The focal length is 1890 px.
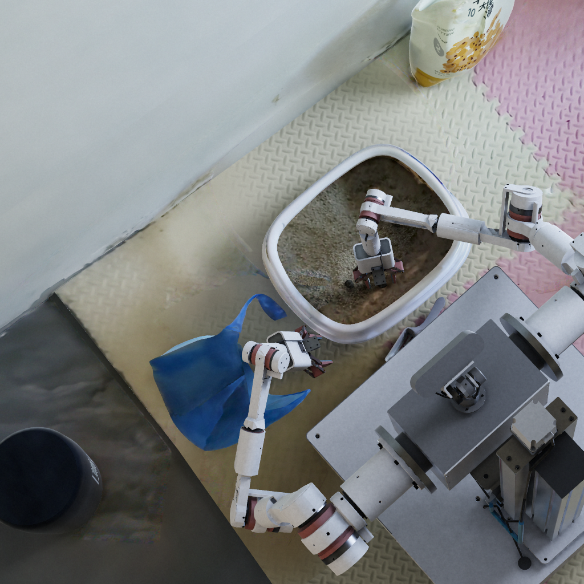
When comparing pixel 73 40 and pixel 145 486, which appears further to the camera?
pixel 145 486

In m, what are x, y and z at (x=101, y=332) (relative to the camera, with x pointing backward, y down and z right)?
(-4.540, 0.098, -0.458)

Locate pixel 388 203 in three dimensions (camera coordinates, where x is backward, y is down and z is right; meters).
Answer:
(-4.178, -0.197, 0.214)

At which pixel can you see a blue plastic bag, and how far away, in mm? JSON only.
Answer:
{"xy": [217, 413], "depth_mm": 4376}

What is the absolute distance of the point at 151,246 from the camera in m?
4.572

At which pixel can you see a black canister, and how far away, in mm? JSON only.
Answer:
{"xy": [35, 494], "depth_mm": 4174}

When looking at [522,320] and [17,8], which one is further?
[522,320]

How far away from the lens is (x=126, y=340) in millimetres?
4530

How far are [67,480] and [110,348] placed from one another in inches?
17.96

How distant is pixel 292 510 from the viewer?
3618 mm

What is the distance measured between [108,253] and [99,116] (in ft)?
2.513

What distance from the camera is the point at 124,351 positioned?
452.4 cm

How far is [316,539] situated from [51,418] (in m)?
1.118

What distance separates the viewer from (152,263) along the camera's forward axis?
4562mm

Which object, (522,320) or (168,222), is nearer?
(522,320)

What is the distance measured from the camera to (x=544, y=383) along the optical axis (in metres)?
3.576

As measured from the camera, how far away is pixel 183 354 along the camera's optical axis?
14.418 feet

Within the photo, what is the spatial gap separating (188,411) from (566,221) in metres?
1.000

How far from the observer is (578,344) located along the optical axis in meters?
4.405
